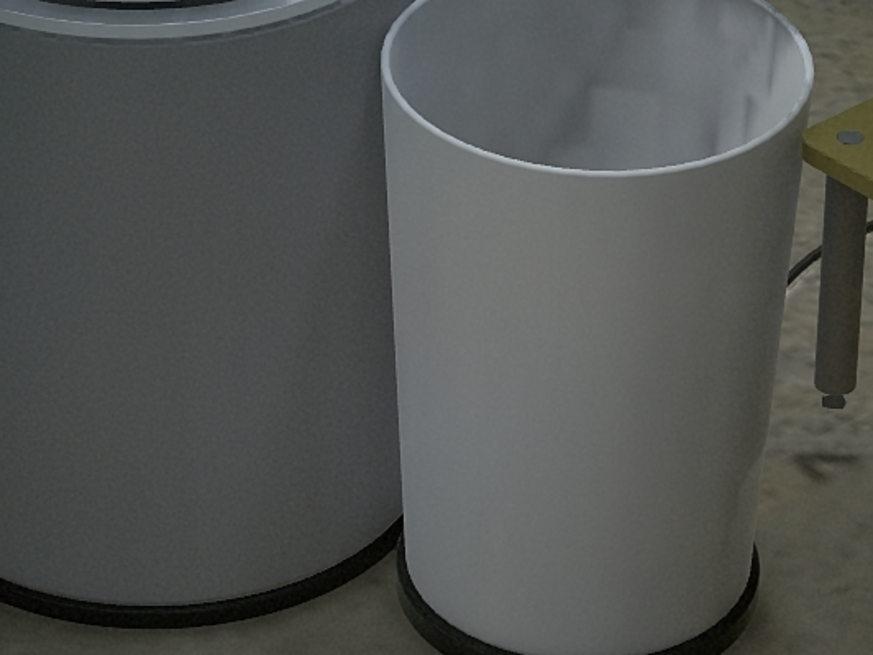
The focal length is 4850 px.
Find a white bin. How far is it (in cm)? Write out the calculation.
Position in the image: (580, 178)
Opposite edges: (395, 347), (779, 347)
Span in the image = 779 - 395 = 384 px
Actual span ~ 18.0 cm
Depth = focal length * actual span / span in the image = 4850 * 18.0 / 384 = 227.3 cm
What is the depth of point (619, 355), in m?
2.213
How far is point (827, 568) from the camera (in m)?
2.420
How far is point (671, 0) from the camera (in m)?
2.318
